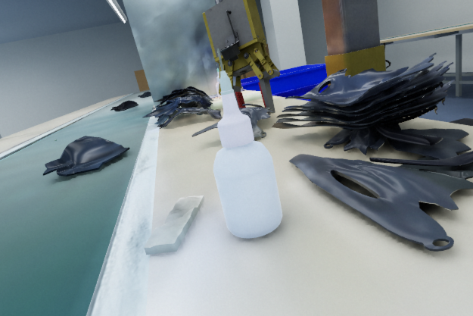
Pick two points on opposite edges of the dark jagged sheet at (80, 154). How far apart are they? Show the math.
Real span ≈ 12.4 cm
Edges: (48, 162), (122, 146)
Span in the image = √((122 - 48)² + (162 - 146)²) = 76 px
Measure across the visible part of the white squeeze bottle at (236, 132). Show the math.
Real span ≈ 10.9 cm
Edges: (223, 65), (257, 237)
Span in the image = √((257 - 223)² + (237 - 65)²) = 175 px
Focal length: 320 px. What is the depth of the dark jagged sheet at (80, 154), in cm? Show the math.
Depth = focal length × real span / span in the image = 320 × 12.4 / 76 = 52.2 cm
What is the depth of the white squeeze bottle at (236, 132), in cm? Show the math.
Depth = focal length × real span / span in the image = 320 × 10.9 / 175 = 19.9 cm
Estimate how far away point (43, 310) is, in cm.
18.8
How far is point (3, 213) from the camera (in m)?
0.386
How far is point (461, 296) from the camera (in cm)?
13.2
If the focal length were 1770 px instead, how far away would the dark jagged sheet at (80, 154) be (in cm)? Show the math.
Depth = focal length × real span / span in the image = 1770 × 12.4 / 76 = 288.8 cm
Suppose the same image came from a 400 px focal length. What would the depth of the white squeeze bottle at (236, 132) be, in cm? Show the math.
Depth = focal length × real span / span in the image = 400 × 10.9 / 175 = 24.9 cm
